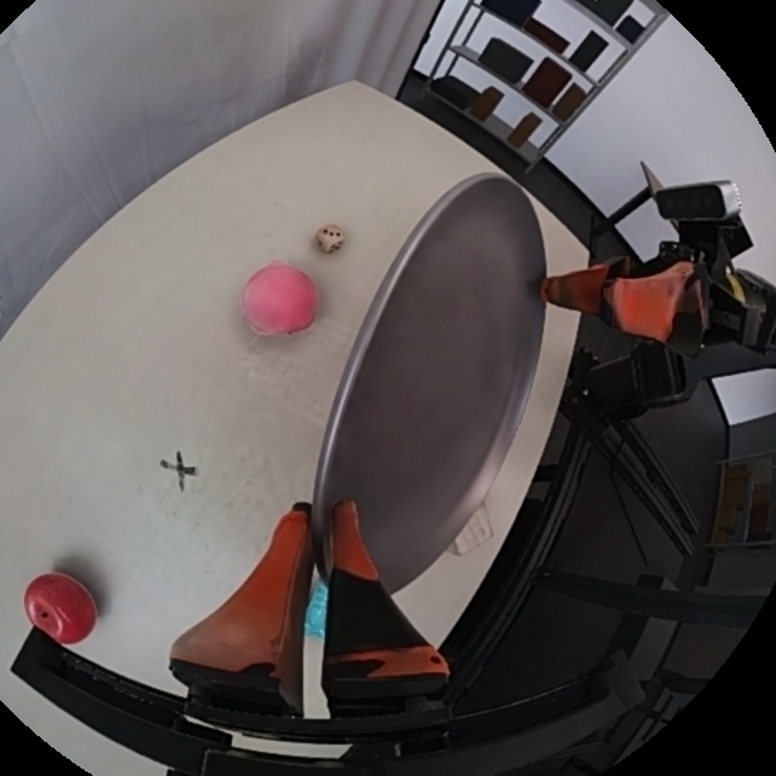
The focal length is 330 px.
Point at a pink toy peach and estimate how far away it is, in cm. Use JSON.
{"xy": [285, 298], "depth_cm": 29.3}
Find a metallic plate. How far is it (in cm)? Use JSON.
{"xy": [474, 335], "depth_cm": 17.6}
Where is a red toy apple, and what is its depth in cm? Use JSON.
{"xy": [73, 621], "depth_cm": 16.8}
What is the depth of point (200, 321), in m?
0.34
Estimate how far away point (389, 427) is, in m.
0.14
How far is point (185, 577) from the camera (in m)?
0.27
